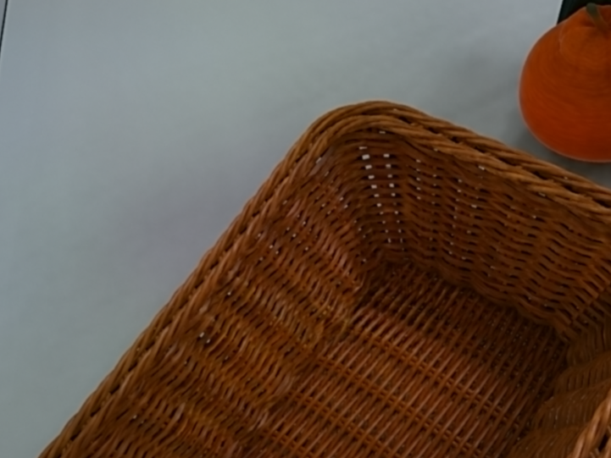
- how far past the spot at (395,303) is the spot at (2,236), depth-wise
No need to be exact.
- roughly 12 cm
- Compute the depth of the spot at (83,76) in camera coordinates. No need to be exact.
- roughly 60 cm
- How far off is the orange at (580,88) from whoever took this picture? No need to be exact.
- roughly 40 cm
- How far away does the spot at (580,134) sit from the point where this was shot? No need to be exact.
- roughly 41 cm
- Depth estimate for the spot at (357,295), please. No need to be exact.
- roughly 43 cm
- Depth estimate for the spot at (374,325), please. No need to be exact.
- roughly 42 cm
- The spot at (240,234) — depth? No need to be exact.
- roughly 38 cm
